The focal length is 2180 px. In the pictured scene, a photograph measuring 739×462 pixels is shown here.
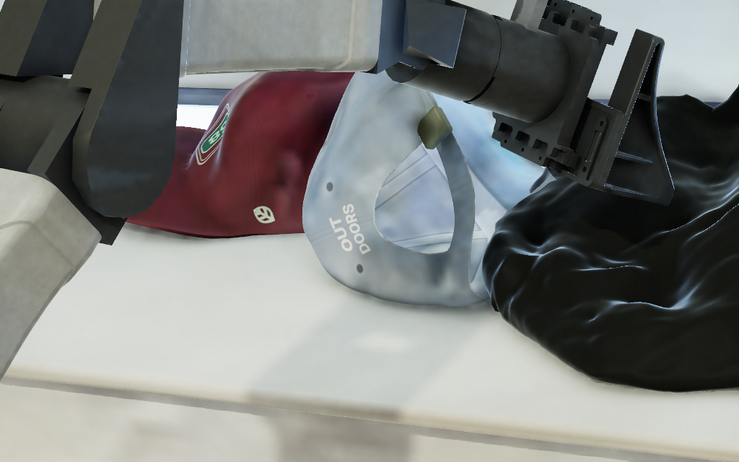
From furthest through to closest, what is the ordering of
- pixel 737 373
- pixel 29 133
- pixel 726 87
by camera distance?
pixel 726 87, pixel 737 373, pixel 29 133

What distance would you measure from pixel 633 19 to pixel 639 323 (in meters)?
0.36

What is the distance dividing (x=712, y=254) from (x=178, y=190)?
1.515ft

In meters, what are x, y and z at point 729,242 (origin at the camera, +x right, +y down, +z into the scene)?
(0.229, 0.007, 1.387)

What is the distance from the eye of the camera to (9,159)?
105.8cm

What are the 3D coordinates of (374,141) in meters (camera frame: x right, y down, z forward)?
(0.003, -0.061, 1.486)

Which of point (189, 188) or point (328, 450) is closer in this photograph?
point (328, 450)

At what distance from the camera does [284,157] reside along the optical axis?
5.251 feet

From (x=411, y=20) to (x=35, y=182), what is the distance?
0.29 m

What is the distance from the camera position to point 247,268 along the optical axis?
1569mm

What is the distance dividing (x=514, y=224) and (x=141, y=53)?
0.50 metres

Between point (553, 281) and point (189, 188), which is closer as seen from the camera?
point (553, 281)

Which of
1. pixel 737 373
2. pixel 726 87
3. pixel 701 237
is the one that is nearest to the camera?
pixel 737 373

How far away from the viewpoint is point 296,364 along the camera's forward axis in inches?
55.92

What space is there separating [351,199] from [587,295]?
0.19 meters

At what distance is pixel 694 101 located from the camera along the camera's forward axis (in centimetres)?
156.5

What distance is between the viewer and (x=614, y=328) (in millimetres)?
1349

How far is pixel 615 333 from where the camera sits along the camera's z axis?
134.4cm

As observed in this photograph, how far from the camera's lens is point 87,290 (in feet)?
5.14

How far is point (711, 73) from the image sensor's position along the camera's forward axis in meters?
1.63

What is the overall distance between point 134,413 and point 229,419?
0.240 ft

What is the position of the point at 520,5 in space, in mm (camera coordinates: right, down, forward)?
(93, -139, 1347)

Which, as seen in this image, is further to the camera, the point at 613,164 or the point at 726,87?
the point at 726,87
